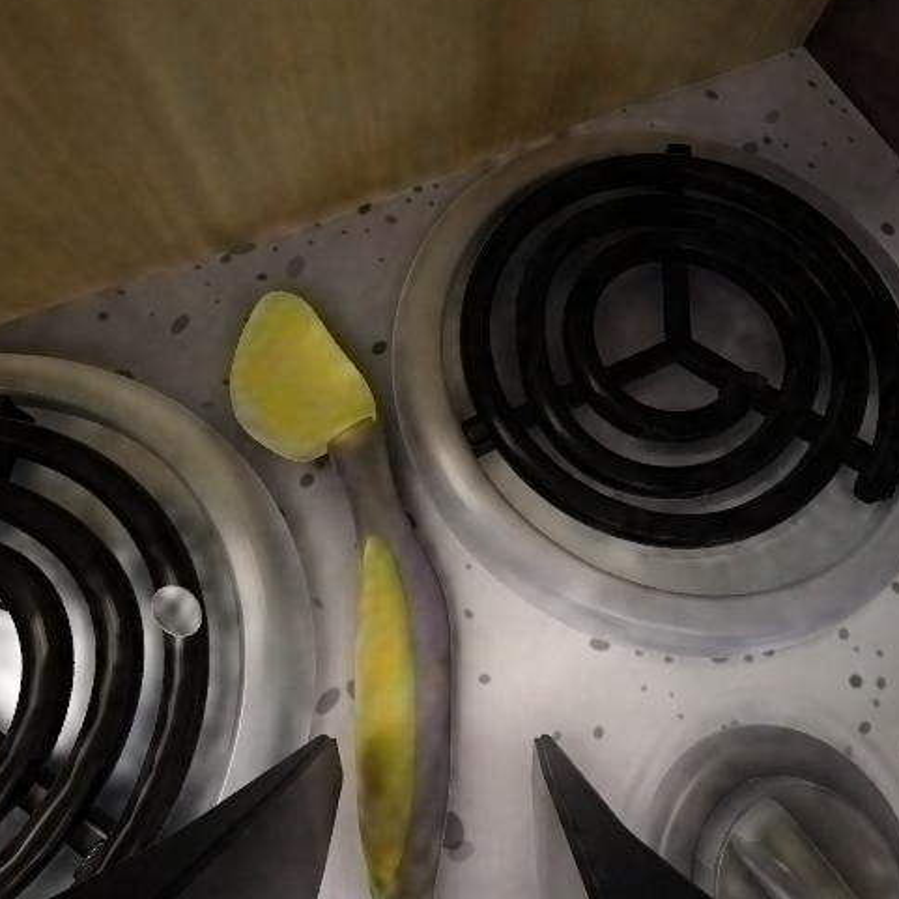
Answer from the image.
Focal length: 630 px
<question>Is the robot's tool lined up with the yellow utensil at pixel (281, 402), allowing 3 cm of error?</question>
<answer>No</answer>
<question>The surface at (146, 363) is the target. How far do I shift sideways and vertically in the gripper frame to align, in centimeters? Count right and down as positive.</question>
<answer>(-7.1, -3.8)</answer>
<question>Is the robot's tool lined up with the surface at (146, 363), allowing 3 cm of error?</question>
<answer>No</answer>
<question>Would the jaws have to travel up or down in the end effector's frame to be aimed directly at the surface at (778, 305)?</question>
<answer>up</answer>
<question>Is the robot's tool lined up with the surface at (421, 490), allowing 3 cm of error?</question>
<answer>Yes</answer>
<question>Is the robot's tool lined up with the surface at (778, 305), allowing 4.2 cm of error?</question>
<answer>No</answer>
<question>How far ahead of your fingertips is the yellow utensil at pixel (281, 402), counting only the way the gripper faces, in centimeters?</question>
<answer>6.4</answer>
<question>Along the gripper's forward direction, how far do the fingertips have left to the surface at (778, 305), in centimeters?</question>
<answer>7.7</answer>
